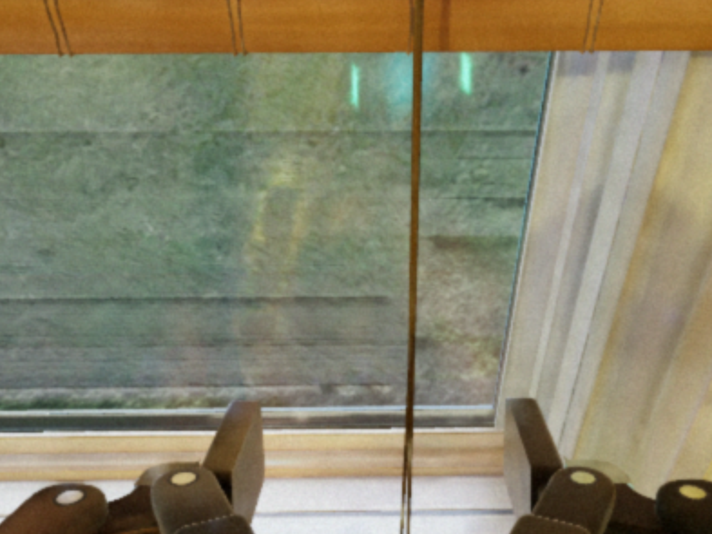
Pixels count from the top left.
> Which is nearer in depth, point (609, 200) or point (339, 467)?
Point (609, 200)
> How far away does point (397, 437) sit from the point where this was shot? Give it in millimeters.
463 mm
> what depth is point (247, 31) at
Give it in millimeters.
225 mm
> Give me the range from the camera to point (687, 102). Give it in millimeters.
252 mm
